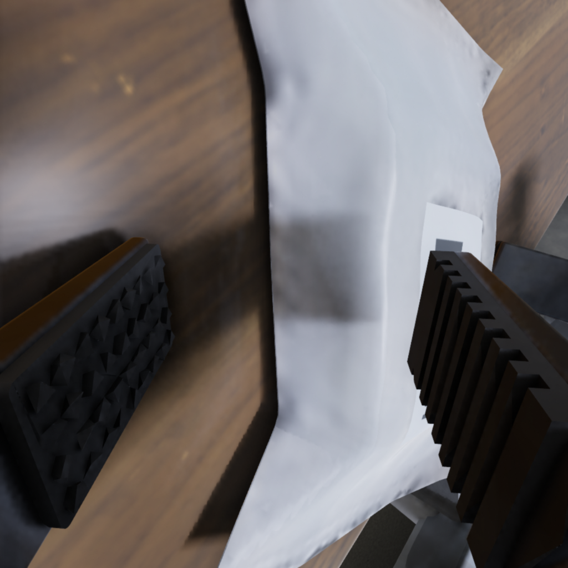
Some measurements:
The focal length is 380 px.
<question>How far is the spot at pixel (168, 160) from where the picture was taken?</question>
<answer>~8.4 cm.</answer>
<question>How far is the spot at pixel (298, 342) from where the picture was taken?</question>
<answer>~9.8 cm.</answer>
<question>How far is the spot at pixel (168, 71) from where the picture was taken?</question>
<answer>~8.1 cm.</answer>
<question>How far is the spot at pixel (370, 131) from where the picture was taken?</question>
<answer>~8.2 cm.</answer>
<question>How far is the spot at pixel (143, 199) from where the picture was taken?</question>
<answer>~8.1 cm.</answer>
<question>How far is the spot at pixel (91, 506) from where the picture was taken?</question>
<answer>~8.4 cm.</answer>
